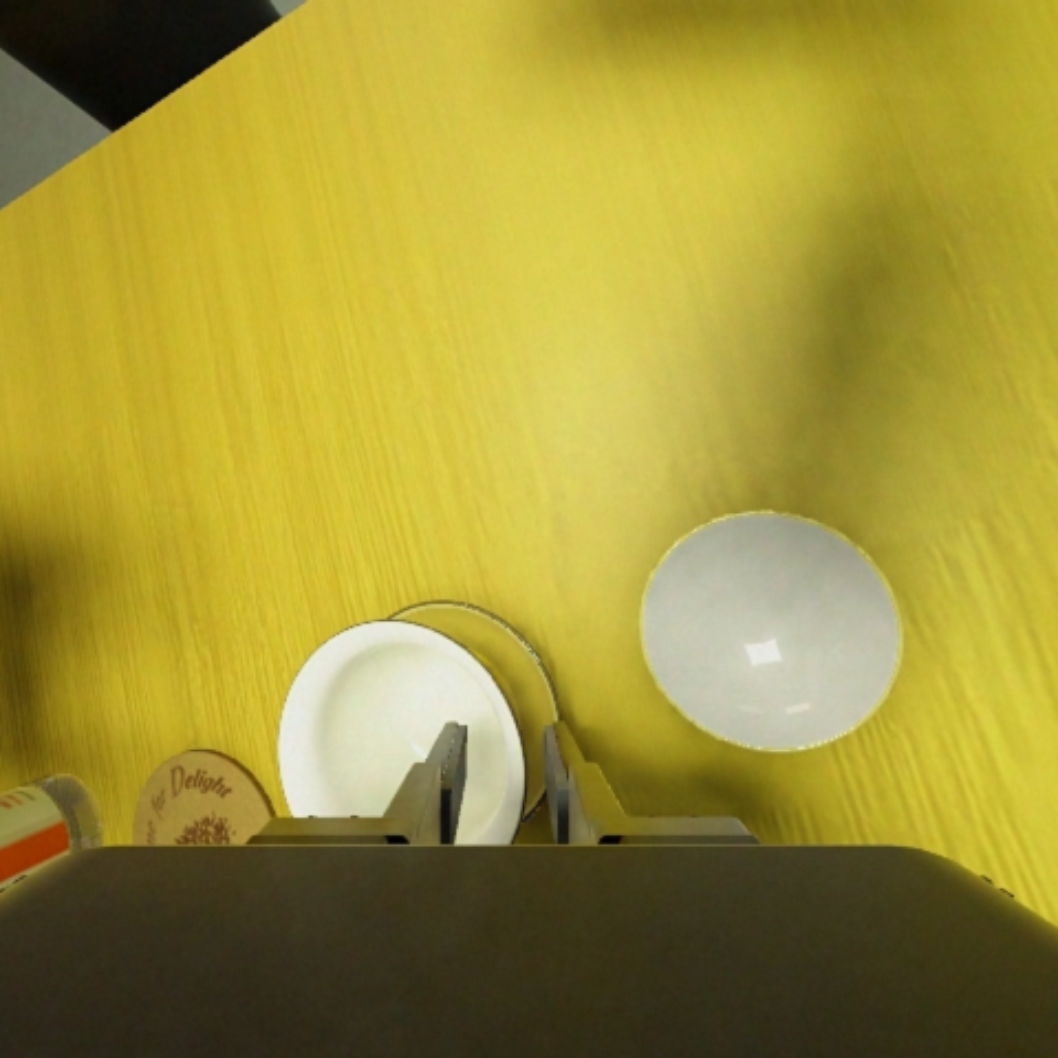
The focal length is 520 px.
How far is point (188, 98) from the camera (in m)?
0.29
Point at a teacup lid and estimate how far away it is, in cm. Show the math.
Position in the image: (799, 605)
Edges: (770, 509), (770, 753)
Span in pixels = 753 - 509 = 244 px
True span ≈ 7.5 cm
Distance from the camera = focal length · true span / span in pixels = 520 · 7.5 / 244 = 16.0 cm
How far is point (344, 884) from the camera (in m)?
0.07
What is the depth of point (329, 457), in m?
0.25
